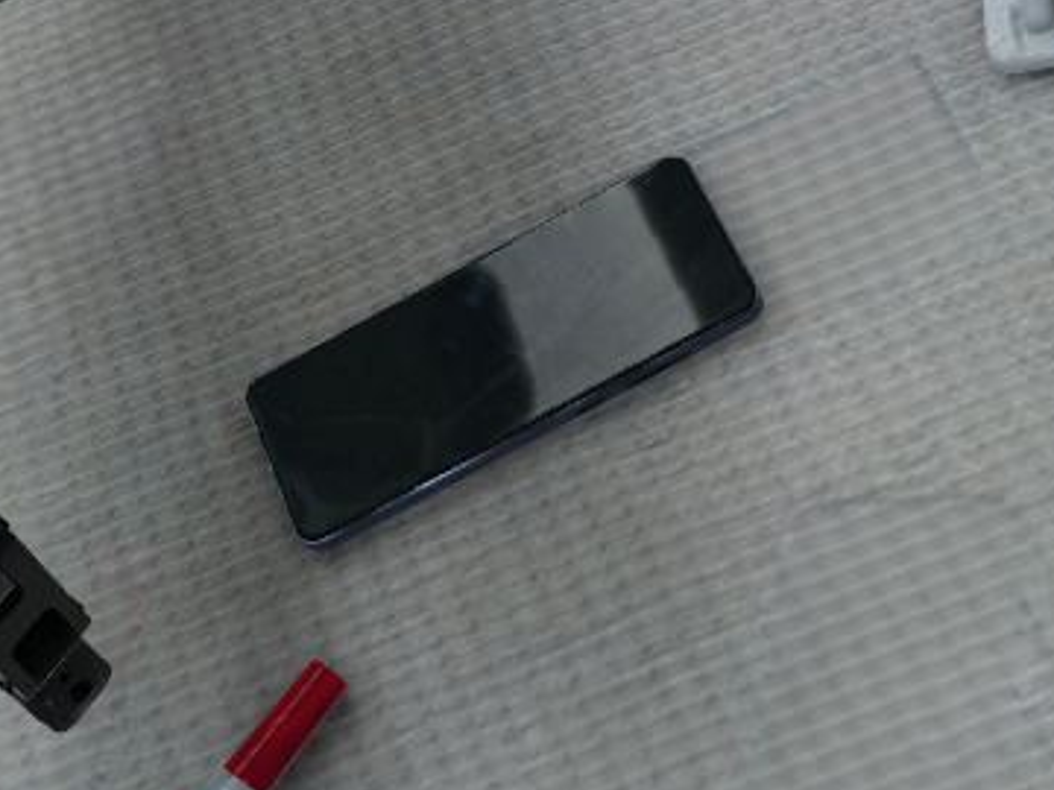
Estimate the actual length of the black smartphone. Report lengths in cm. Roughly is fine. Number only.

16

